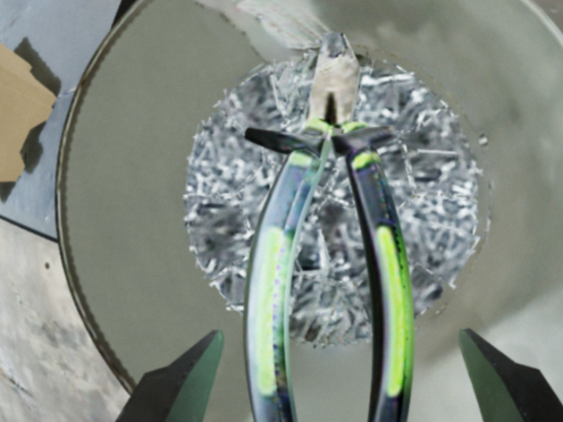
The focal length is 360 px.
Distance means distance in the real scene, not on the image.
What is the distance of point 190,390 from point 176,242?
0.401 feet

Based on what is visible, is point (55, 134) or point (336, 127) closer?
point (336, 127)

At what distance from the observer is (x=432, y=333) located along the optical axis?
16.3 cm

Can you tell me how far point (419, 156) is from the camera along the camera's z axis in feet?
0.580

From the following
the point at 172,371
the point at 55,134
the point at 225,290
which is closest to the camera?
the point at 172,371

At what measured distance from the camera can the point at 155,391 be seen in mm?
82

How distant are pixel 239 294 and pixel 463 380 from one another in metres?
0.124

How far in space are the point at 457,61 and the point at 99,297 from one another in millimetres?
205

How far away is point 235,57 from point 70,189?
0.115m

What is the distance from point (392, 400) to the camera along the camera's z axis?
0.110m

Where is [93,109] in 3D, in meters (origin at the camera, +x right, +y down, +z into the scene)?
(-0.091, -0.045, 0.149)

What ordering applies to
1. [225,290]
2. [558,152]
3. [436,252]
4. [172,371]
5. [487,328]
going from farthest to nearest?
[225,290], [436,252], [487,328], [558,152], [172,371]

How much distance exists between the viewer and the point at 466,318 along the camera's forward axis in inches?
5.93

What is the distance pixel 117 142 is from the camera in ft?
0.548

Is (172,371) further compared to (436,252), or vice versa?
(436,252)

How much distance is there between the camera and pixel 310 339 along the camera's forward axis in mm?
188

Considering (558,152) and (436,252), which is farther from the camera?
(436,252)

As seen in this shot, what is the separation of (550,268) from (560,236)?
0.014m

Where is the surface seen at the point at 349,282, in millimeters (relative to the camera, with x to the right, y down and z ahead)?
(35, 38, 184)

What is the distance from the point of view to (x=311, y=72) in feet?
0.634

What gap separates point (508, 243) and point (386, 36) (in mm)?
127

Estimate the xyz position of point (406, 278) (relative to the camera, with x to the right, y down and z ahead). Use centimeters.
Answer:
(4.6, 2.6, 12.7)

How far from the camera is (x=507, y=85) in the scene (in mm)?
132
